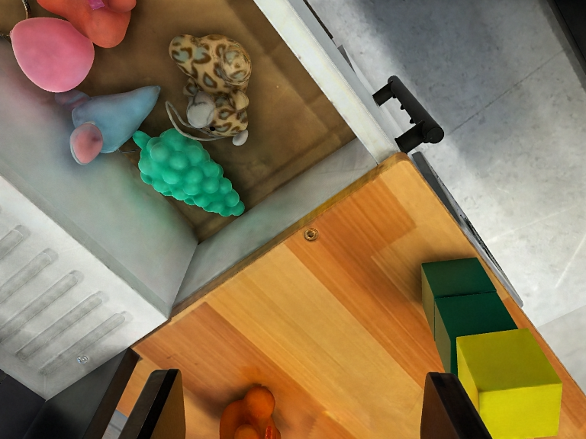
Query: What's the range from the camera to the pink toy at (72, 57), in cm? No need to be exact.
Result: approx. 26 centimetres
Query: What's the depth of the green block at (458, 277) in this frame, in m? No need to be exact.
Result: approx. 0.23 metres
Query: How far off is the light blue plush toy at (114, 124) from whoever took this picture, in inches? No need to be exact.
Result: approx. 11 inches
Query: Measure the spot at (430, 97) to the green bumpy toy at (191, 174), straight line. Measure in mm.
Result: approx. 584 millimetres
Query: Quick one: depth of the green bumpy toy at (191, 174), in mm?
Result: approx. 294 millimetres
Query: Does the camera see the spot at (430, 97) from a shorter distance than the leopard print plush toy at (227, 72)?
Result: no
